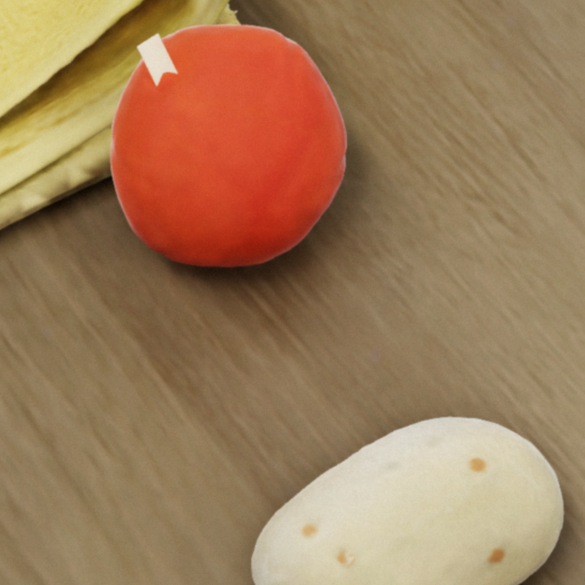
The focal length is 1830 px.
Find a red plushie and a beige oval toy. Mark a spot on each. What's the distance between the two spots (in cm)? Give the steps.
Red plushie: at (195, 121), depth ≈ 36.8 cm
Beige oval toy: at (479, 536), depth ≈ 33.6 cm
Difference in the image plane ≈ 9.8 cm
Depth difference = 36.8 - 33.6 = 3.2 cm
Distance = sqrt(difference in the image plane^2 + depth difference^2) = sqrt(9.8^2 + 3.2^2) = 10.3 cm
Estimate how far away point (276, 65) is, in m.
0.377
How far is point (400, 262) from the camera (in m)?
0.406
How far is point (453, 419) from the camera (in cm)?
35.1
